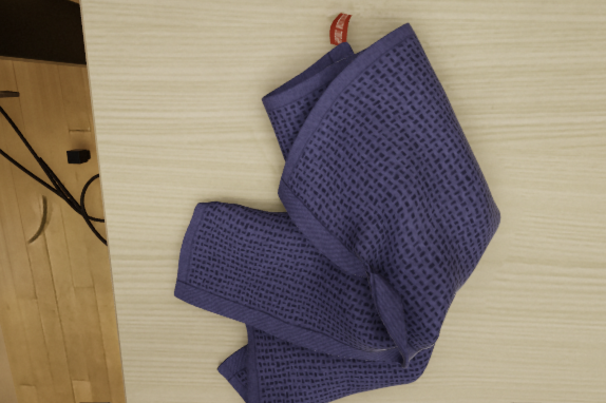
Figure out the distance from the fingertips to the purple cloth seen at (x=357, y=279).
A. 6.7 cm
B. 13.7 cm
B
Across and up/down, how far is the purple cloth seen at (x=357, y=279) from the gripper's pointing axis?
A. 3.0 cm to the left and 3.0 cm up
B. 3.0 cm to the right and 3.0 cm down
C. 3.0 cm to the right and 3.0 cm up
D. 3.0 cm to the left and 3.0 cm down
B
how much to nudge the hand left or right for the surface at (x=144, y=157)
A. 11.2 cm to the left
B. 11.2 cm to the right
A
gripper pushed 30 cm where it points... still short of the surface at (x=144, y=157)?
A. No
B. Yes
A
